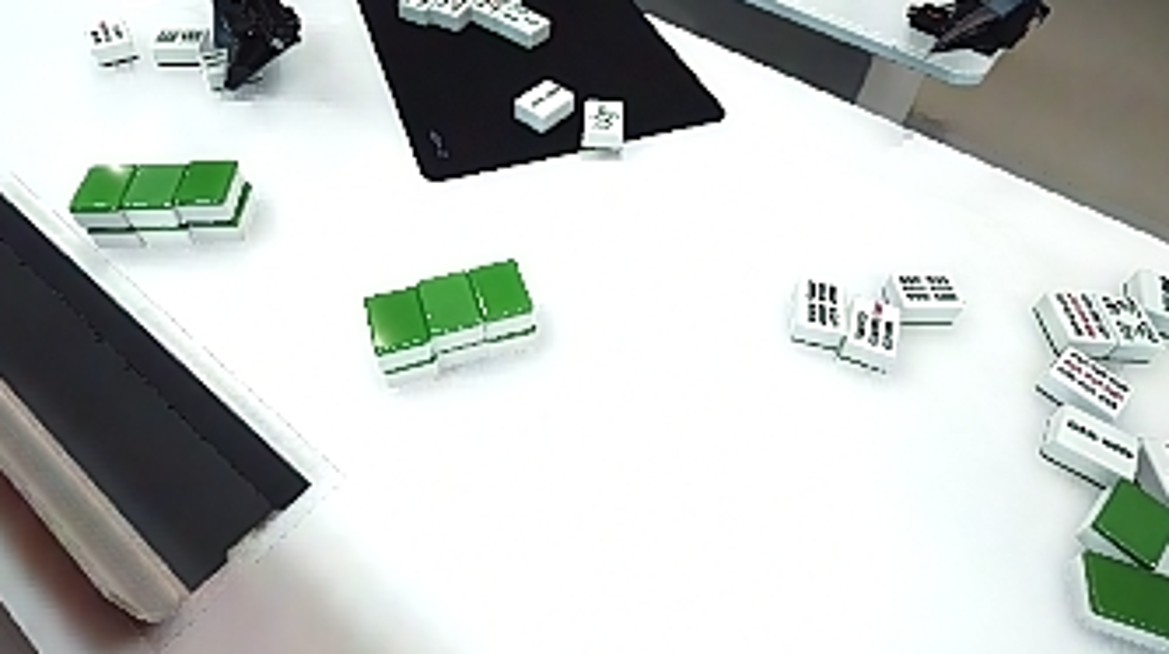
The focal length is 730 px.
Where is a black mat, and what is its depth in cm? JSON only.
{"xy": [442, 127], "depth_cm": 63.4}
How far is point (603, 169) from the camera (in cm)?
61.8
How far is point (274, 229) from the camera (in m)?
0.55
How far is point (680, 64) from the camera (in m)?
0.73
